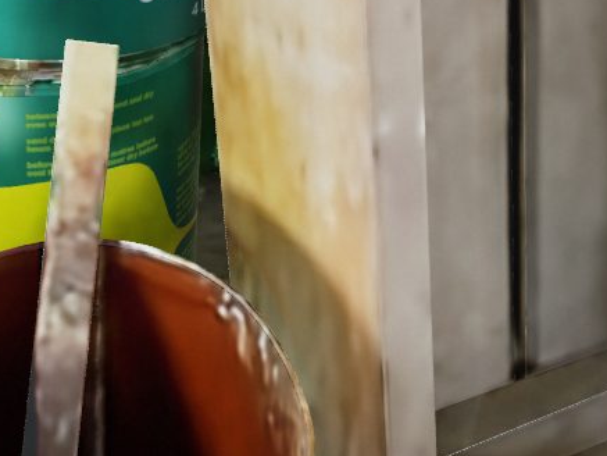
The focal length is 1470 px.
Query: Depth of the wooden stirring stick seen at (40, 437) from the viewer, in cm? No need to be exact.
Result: 47
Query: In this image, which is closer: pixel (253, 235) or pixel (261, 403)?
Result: pixel (261, 403)
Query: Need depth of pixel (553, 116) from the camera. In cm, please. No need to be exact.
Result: 65
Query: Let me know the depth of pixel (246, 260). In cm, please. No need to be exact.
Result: 59
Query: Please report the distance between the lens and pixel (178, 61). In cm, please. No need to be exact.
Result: 65
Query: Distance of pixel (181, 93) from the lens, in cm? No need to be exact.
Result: 66
